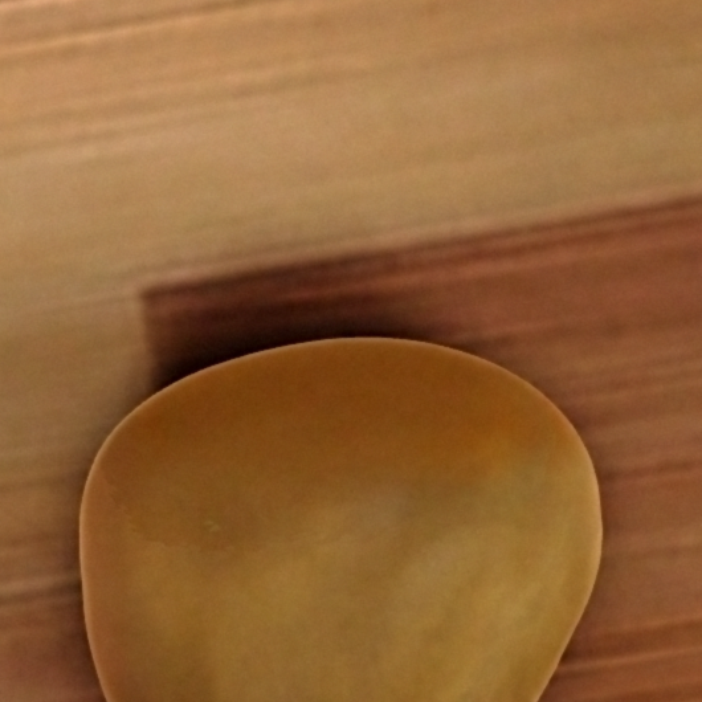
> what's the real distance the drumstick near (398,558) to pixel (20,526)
Roughly 2.1 inches.
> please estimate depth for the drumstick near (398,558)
Roughly 5.8 inches.
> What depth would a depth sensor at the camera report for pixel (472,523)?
Roughly 5.9 inches.
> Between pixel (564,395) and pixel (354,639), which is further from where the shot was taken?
Pixel (564,395).
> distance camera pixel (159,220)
Roughly 7.0 inches.
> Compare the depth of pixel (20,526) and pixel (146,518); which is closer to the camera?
Pixel (146,518).
